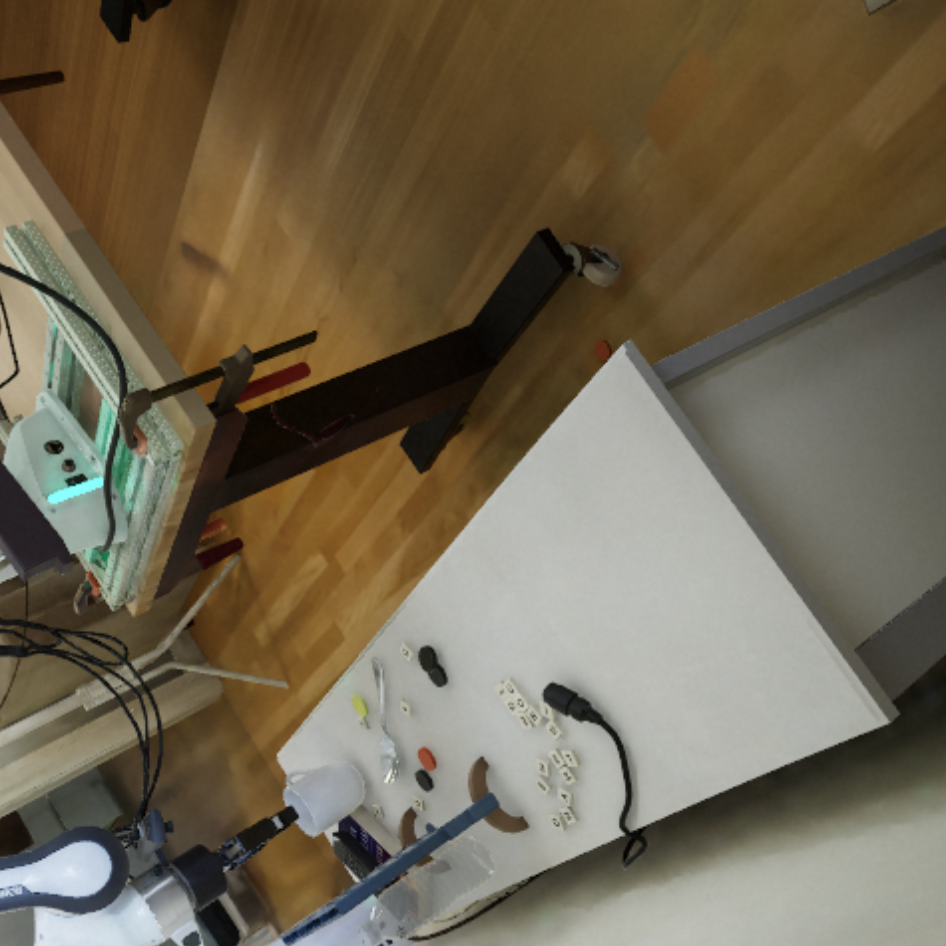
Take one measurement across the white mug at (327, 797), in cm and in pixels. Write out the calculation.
Real size ≈ 8.5 cm
Edge pixels: (311, 769), (340, 820)
Size in pixels = √((340 - 311)² + (820 - 769)²) = 59 px
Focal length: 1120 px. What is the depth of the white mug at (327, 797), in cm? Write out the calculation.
Distance from the camera = focal length · real size / size in pixels = 1120 · 8.5 / 59 = 161.4 cm
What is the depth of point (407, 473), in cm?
239.8
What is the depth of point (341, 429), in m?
1.608
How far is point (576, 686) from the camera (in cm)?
114.3
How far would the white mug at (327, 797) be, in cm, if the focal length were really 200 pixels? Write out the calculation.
Distance from the camera = focal length · real size / size in pixels = 200 · 8.5 / 59 = 28.8 cm
